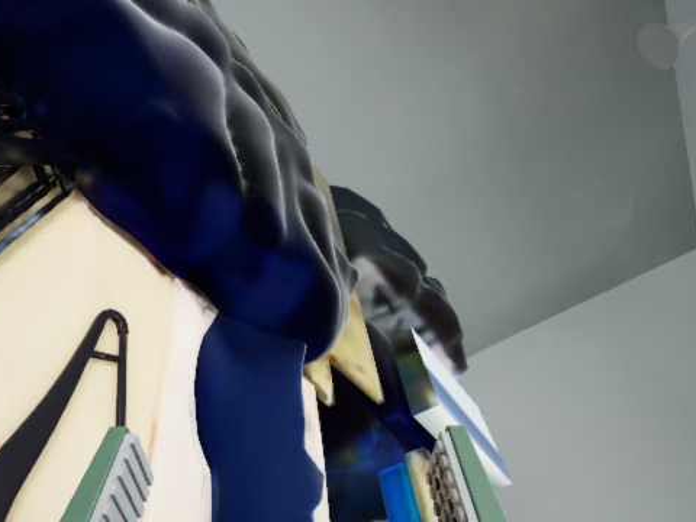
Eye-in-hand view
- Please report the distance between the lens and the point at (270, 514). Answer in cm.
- 38.0 centimeters
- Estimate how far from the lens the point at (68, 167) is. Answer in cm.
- 38.7 centimeters
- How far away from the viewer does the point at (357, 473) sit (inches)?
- 48.7 inches
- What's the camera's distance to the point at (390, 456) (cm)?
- 127.3 centimeters
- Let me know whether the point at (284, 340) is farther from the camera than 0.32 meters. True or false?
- true
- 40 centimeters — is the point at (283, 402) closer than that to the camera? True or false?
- false
